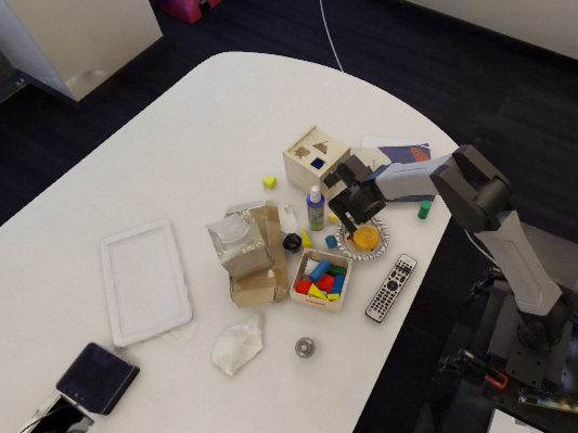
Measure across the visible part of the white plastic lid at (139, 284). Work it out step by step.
Physical span ≈ 20.7 cm
Edge pixels: (106, 293), (184, 273)
Span in pixels = √((184 - 106)² + (293 - 273)²) = 81 px
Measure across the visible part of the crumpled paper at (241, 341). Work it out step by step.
Physical span ≈ 9.4 cm
Edge pixels: (229, 328), (254, 354)
Span in pixels = √((254 - 229)² + (354 - 328)²) = 36 px
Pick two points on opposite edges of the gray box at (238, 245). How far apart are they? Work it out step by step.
Physical span ≈ 11.4 cm
Edge pixels: (218, 255), (262, 235)
Span in pixels = √((262 - 218)² + (255 - 235)²) = 48 px
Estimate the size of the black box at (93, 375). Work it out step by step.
Physical span ≈ 13.6 cm
Edge pixels: (73, 361), (122, 395)
Span in pixels = √((122 - 73)² + (395 - 361)²) = 60 px
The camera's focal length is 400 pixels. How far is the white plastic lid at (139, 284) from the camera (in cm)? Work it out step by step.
Depth = focal length · physical span / span in pixels = 400 · 20.7 / 81 = 102.2 cm
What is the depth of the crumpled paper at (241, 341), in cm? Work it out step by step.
Depth = focal length · physical span / span in pixels = 400 · 9.4 / 36 = 104.4 cm
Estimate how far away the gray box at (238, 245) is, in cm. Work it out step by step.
Depth = focal length · physical span / span in pixels = 400 · 11.4 / 48 = 95.0 cm
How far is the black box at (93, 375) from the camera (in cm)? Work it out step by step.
Depth = focal length · physical span / span in pixels = 400 · 13.6 / 60 = 90.7 cm
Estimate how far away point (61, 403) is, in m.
0.957
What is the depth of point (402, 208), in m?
1.214
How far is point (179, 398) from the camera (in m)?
0.959
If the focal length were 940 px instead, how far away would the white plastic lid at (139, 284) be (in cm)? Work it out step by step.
Depth = focal length · physical span / span in pixels = 940 · 20.7 / 81 = 240.2 cm
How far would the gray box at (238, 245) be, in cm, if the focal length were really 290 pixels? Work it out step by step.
Depth = focal length · physical span / span in pixels = 290 · 11.4 / 48 = 68.9 cm
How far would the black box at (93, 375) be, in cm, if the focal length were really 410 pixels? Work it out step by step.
Depth = focal length · physical span / span in pixels = 410 · 13.6 / 60 = 92.9 cm
